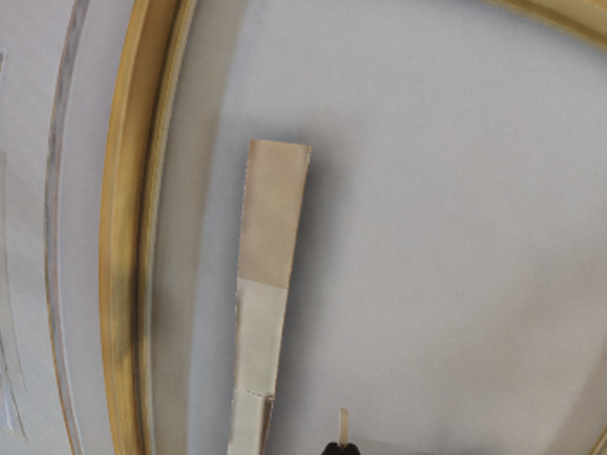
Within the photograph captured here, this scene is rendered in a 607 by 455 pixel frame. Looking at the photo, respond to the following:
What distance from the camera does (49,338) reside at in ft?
0.457

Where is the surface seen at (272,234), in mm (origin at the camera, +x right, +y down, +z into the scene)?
(-8, 2, 108)

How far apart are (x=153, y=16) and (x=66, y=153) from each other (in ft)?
0.196

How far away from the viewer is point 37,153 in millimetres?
122

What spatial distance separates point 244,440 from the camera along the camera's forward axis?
12.5cm

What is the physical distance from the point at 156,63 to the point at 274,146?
0.044 metres

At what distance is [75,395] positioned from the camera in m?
0.147

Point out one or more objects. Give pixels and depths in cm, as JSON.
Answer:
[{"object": "off-white strip", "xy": [255, 282], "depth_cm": 11.2}]

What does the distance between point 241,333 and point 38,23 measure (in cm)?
13.6

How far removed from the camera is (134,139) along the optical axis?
0.104 m

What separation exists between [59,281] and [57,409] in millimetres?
69

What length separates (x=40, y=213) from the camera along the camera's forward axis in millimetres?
127

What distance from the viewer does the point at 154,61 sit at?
0.102m

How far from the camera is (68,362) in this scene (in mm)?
143

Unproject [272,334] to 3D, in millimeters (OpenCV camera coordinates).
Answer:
(-9, 32, 114)

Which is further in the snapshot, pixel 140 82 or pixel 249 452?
pixel 249 452
